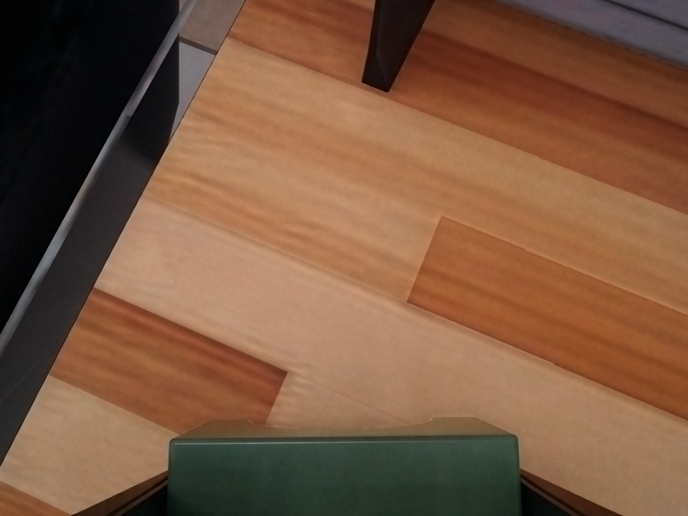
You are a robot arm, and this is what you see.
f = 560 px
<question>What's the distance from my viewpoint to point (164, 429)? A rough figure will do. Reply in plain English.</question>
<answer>Judging by eye, point (164, 429) is 16 centimeters from the camera.</answer>
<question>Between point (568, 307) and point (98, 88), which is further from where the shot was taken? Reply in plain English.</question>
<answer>Between point (98, 88) and point (568, 307), the greater distance from the camera belongs to point (98, 88).</answer>
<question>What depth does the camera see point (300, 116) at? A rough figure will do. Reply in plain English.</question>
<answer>From the lens, point (300, 116) is about 18 centimeters away.</answer>
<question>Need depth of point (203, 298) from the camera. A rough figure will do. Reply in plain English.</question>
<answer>The depth at point (203, 298) is 17 centimeters.</answer>
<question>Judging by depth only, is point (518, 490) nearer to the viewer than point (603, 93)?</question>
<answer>yep</answer>
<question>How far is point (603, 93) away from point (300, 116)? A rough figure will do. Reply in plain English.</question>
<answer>distance from point (603, 93) to point (300, 116) is roughly 10 centimeters</answer>
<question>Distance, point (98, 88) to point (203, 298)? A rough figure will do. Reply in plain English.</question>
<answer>Taking depth into account, point (98, 88) and point (203, 298) are 28 centimeters apart.</answer>
